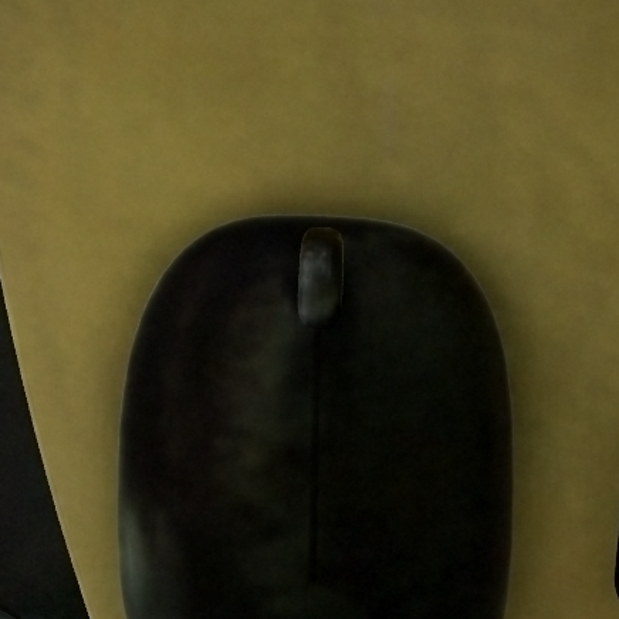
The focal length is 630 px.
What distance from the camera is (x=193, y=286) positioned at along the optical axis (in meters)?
0.089

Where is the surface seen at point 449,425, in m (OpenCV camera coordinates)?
(0.019, 0.016, 0.086)

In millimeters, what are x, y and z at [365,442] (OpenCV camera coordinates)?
(7, 18, 84)

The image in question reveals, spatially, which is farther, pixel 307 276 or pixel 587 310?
pixel 587 310

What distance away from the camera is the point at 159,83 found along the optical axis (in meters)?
0.105

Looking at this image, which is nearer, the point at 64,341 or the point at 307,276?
the point at 307,276

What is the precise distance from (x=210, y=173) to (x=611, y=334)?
7.5cm

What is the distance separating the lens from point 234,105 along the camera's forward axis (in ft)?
0.347

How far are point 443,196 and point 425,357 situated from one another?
0.111 feet

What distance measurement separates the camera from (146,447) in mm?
87

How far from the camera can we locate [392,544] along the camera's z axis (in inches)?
3.24

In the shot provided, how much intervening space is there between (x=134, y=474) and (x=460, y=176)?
0.070m

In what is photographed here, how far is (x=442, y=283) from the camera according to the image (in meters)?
0.090

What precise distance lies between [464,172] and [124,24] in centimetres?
6.1

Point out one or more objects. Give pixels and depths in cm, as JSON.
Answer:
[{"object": "black computer mouse", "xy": [347, 554], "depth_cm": 8.2}]

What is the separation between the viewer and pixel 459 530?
8.5 cm

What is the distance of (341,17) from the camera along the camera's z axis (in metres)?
0.103

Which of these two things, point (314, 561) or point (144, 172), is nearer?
point (314, 561)
